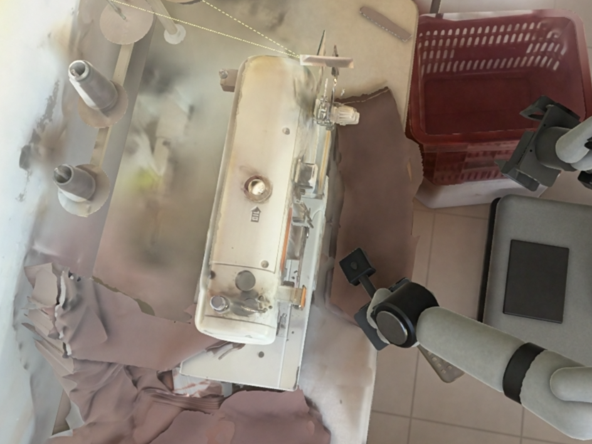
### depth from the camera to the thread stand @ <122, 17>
1.08 m.

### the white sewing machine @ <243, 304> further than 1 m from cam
Nope.

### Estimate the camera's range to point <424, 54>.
1.95 m.

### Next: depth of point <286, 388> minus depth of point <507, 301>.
-0.69 m.

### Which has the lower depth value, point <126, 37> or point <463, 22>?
Point <126, 37>.

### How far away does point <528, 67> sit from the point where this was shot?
2.00 m.

